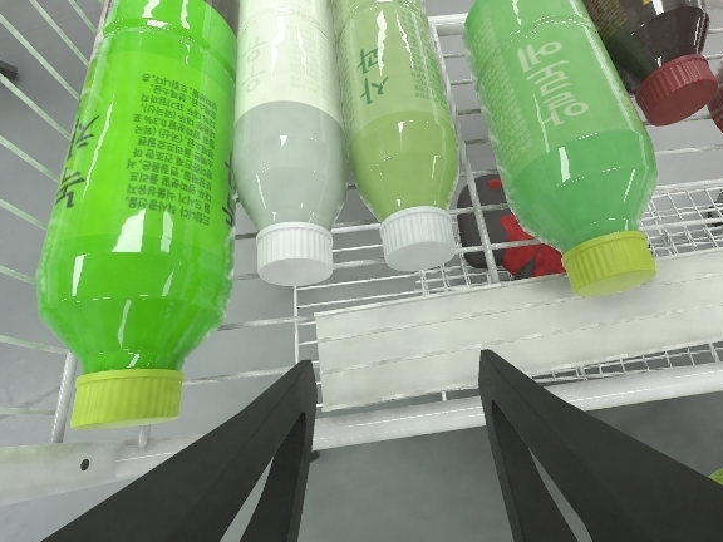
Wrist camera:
Tell me which of the white bottle located at (276, 74) and the light green bottle located at (573, 173) is more distant from the lens. Tell me briefly.
Answer: Probably the white bottle.
Which sits further from the lens, the pale green bottle located at (378, 113) or the surface at (455, 217)? Tell me briefly.
Answer: The surface at (455, 217).
the depth at the surface at (633, 295) (metres)? Tell me briefly.
Answer: That's 0.161 metres.
